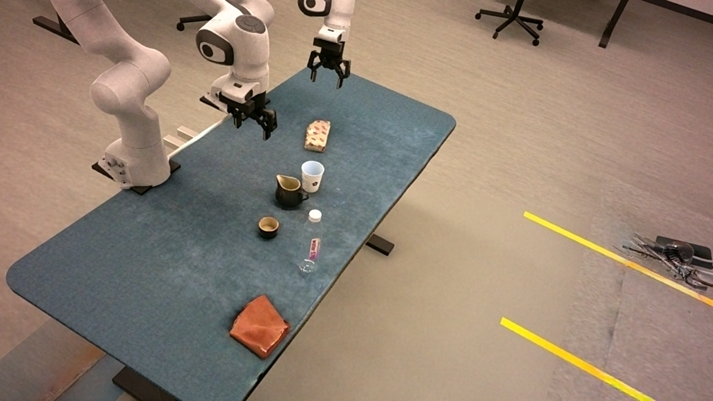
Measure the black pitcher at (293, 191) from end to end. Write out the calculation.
Physical size ≈ 10.8 cm
Endpoints: (275, 190), (308, 193)
Size in pixels = sqrt((308 - 275)^2 + (193 - 190)^2) = 33 px
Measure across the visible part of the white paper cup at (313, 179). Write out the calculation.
Physical size ≈ 10.1 cm
Endpoints: (313, 161), (313, 192)
Size in pixels = 192 - 161 = 31 px
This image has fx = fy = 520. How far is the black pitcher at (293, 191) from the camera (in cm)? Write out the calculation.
Distance = focal length * physical size / size in pixels = 520 * 10.8 / 33 = 170.2 cm
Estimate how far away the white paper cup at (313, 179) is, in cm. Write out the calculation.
Distance = focal length * physical size / size in pixels = 520 * 10.1 / 31 = 169.4 cm
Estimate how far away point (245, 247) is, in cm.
150.3
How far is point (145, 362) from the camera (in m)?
1.213
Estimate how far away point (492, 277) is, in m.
2.564
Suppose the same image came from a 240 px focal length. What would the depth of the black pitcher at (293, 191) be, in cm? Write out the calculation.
Distance = focal length * physical size / size in pixels = 240 * 10.8 / 33 = 78.5 cm
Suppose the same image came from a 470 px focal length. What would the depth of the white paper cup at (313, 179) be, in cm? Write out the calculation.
Distance = focal length * physical size / size in pixels = 470 * 10.1 / 31 = 153.1 cm
